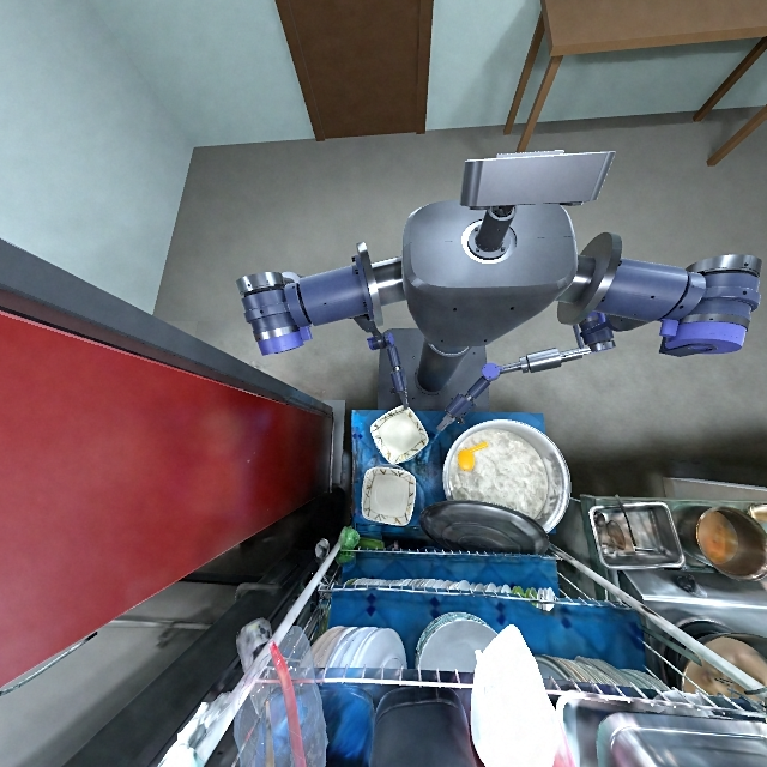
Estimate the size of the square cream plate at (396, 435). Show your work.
Physical span: about 22.0 cm
Edges: (386, 413), (412, 456)
Span in pixels = sqrt((412 - 386)^2 + (456 - 413)^2) = 50 px
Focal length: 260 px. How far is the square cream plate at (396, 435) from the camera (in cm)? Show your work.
Distance = focal length * physical span / span in pixels = 260 * 22.0 / 50 = 114.4 cm
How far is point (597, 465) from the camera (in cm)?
159.8
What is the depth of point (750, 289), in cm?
44.4
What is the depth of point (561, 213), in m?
0.454
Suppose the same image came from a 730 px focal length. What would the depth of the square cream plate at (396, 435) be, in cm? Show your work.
Distance = focal length * physical span / span in pixels = 730 * 22.0 / 50 = 321.2 cm
